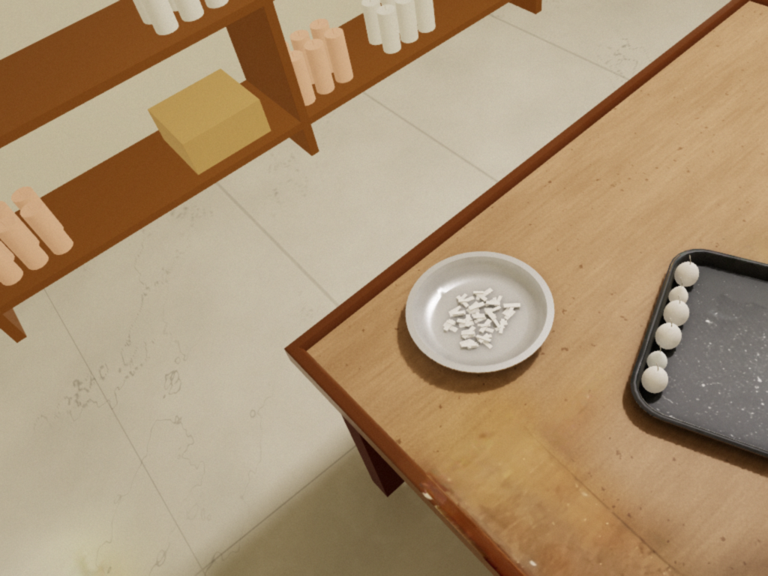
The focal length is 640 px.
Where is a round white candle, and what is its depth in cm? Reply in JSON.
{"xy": [684, 270], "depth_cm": 89.6}
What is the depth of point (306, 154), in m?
2.07
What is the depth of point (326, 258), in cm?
178.7
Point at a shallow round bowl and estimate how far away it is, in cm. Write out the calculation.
Position in the image: (471, 268)
Edges: (405, 312), (554, 312)
Span in the image = 554 - 405 = 149 px
Physical span: about 20.9 cm
Depth = focal length * physical span / span in the image = 640 * 20.9 / 149 = 89.8 cm
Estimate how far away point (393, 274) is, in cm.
101.1
